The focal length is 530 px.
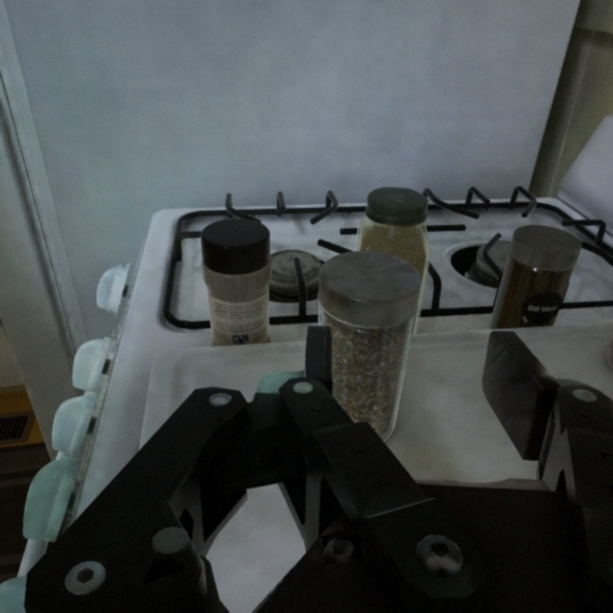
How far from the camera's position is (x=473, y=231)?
2.125ft

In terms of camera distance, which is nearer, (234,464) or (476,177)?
(234,464)

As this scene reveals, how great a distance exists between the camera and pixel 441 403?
29.6 cm

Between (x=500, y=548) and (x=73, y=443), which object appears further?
(x=73, y=443)

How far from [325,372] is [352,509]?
53mm

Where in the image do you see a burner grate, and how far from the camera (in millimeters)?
(178, 230), 563 millimeters

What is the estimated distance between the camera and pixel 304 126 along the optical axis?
2.086ft

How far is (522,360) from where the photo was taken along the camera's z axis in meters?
0.143

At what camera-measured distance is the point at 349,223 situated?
2.078 ft

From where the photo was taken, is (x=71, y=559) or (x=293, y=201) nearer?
(x=71, y=559)

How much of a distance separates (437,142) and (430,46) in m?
0.114

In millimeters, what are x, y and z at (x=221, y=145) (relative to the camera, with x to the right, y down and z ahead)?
(-102, -194, 631)

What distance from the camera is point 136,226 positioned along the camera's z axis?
2.191 ft

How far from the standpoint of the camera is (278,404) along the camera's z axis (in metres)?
0.124

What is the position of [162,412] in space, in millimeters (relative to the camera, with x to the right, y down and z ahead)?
(-78, 57, 284)

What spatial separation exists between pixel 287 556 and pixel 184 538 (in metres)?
0.155

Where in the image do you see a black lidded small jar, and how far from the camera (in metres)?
(232,294), 0.333 metres

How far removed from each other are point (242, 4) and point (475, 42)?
0.273m

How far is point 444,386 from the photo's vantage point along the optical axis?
0.308m
